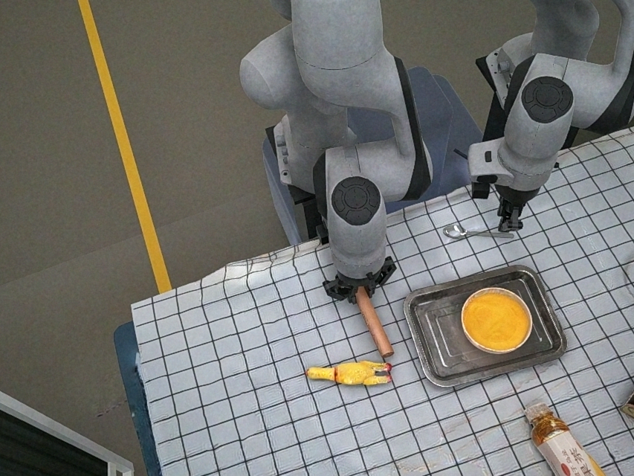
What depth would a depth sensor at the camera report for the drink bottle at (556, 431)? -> roughly 1022 mm
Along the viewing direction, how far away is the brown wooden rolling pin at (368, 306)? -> roughly 1184 mm
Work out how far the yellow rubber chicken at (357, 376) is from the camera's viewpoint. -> roughly 1121 mm
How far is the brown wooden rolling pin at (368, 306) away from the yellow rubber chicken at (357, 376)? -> roughly 132 mm
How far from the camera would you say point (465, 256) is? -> roughly 1245 mm
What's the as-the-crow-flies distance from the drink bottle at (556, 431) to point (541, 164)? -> roughly 415 mm
